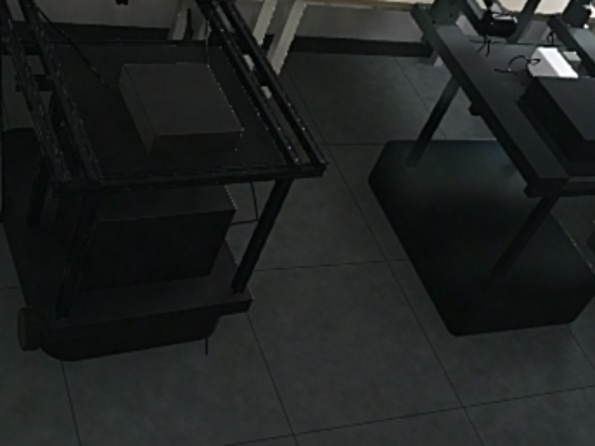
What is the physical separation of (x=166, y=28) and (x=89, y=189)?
1802 millimetres

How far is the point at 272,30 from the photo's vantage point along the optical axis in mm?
3978

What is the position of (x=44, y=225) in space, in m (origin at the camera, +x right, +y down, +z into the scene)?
(-0.704, 0.006, 2.640)

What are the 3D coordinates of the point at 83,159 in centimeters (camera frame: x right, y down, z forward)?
(-47.8, -14.2, 211.9)

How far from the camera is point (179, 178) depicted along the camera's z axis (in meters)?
2.221

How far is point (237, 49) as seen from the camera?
2611 millimetres

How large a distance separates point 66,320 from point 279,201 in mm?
625

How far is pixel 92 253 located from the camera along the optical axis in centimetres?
241.7

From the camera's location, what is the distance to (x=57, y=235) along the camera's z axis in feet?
8.632

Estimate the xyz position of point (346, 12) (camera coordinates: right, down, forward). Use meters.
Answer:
(0.212, -0.906, 4.051)

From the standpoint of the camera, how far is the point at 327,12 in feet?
13.165

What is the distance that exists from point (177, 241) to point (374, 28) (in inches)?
78.76

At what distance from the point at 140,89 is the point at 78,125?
7.30 inches

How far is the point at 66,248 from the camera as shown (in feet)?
8.449

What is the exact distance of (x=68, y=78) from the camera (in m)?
2.331

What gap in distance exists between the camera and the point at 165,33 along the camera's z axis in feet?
12.399
